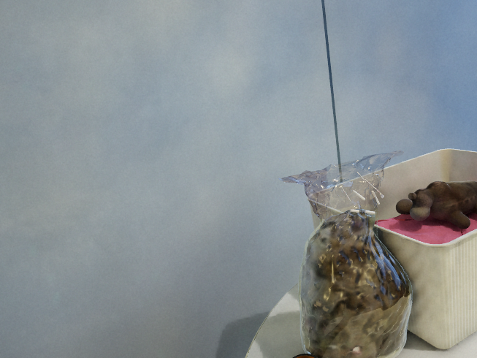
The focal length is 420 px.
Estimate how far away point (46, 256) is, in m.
0.699
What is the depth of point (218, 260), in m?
0.940
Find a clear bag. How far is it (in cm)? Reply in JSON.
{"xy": [347, 287], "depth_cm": 52.2}
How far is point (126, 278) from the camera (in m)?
0.797
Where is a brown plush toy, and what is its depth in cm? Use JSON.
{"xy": [461, 202], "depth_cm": 70.7}
